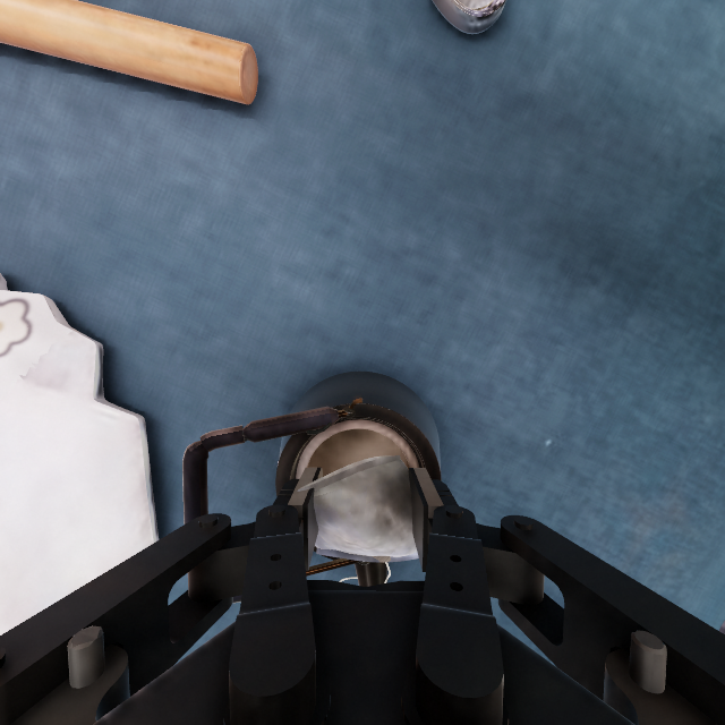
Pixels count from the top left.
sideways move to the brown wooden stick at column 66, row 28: Left 15.4 cm
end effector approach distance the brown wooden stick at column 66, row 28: 5.3 cm
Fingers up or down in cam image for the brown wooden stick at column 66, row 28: Up
